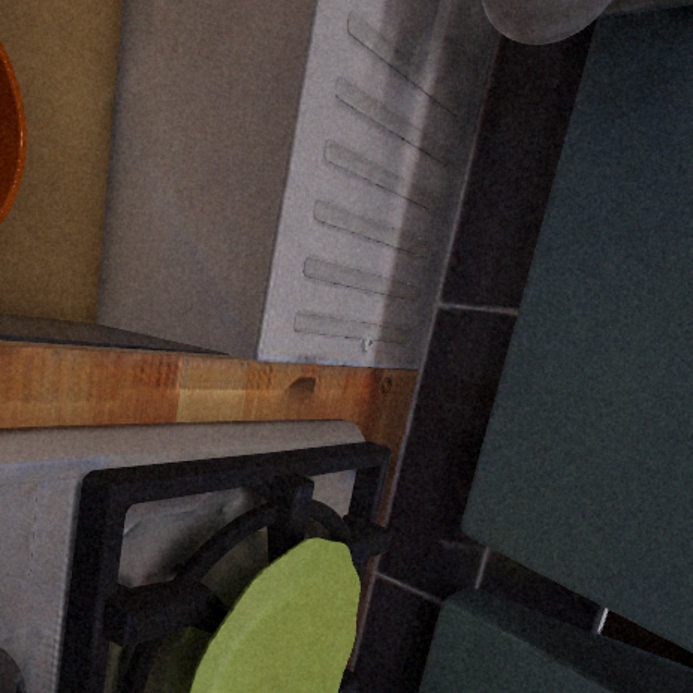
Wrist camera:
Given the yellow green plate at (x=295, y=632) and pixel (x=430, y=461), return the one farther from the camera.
pixel (x=430, y=461)
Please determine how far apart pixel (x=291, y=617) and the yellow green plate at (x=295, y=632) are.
approximately 9 mm
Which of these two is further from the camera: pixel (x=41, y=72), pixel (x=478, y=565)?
pixel (x=478, y=565)
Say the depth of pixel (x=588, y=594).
approximately 219 mm
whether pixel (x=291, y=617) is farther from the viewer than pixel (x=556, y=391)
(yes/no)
no
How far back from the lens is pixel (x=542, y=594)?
approximately 264 mm
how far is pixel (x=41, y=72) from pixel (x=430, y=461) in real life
approximately 223 mm
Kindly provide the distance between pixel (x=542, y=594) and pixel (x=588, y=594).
approximately 49 mm
